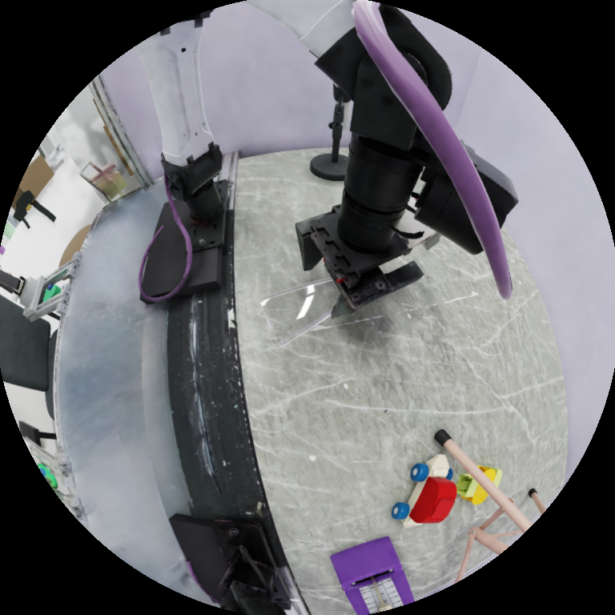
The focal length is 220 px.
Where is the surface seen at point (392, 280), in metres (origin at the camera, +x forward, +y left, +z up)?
(0.214, -0.090, 0.028)

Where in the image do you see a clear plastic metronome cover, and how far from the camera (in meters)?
(315,301), 0.294 meters

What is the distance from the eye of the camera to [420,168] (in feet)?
0.37

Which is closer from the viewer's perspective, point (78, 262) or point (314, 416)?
point (314, 416)

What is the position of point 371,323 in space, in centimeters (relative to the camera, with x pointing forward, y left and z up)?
(30.0, -9.3, -2.4)

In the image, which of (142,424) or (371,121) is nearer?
(371,121)

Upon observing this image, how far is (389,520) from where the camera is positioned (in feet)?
0.61

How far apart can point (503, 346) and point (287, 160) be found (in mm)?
639

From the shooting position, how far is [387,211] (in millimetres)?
147

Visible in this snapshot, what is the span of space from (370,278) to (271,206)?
0.28 meters

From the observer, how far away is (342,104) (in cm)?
28.6

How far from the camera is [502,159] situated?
32.7 cm

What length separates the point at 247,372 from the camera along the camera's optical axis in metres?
0.27

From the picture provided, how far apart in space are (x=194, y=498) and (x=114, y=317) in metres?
0.35

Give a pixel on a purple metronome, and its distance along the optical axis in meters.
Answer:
(371, 543), 0.164 meters

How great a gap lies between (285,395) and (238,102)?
65.6 centimetres

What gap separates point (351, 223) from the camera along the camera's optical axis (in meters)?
0.17

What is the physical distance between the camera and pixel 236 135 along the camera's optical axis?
443mm

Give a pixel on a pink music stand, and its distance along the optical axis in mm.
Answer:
(473,472), 149 mm

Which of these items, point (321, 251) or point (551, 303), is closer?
point (321, 251)

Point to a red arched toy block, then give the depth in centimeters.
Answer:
(444, 492), 15.0 centimeters
